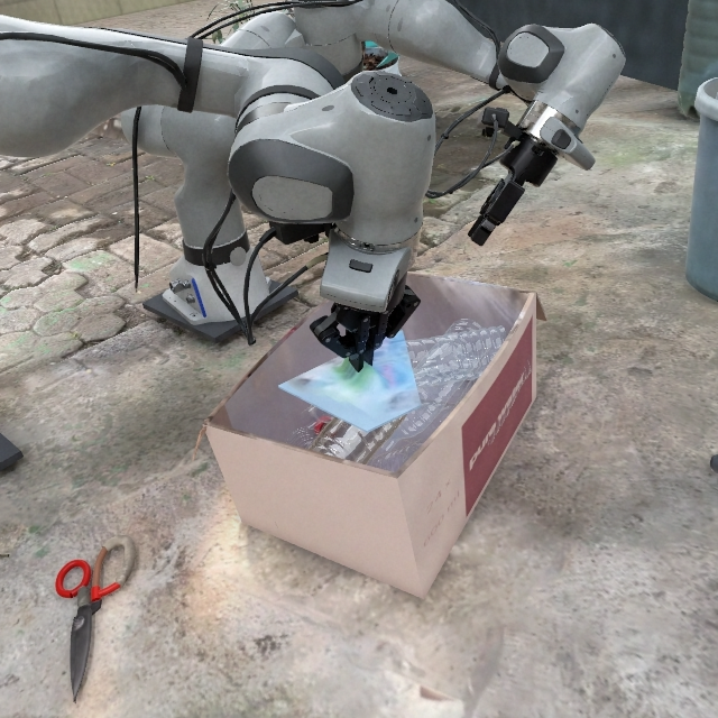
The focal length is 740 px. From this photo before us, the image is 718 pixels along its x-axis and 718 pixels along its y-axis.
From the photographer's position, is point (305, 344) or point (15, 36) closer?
point (15, 36)

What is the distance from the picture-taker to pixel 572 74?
1055mm

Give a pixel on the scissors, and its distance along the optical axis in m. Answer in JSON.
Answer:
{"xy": [76, 666], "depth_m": 0.797}

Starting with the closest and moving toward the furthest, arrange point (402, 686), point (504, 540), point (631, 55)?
point (402, 686) → point (504, 540) → point (631, 55)

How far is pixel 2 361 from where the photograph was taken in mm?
1351

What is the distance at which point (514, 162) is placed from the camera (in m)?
1.098

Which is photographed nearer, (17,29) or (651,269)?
(17,29)

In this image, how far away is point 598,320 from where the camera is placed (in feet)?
3.968

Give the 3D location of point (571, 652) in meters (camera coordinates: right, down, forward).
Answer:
(0.212, 0.293, 0.737)

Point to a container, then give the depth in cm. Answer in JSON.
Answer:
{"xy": [511, 402], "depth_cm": 94.3}

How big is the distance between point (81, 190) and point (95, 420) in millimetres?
1184

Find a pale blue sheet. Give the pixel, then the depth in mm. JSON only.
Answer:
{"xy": [343, 390], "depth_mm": 859}

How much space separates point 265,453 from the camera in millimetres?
809

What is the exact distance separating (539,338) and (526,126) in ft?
1.075

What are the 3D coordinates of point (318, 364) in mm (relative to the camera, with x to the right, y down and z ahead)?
(-57, 7, 1032)

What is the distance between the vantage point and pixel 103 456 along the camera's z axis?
1.094 m

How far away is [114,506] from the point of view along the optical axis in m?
1.001

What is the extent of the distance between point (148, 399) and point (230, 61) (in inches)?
26.04

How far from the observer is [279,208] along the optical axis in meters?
0.636

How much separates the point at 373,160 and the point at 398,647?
0.493 meters
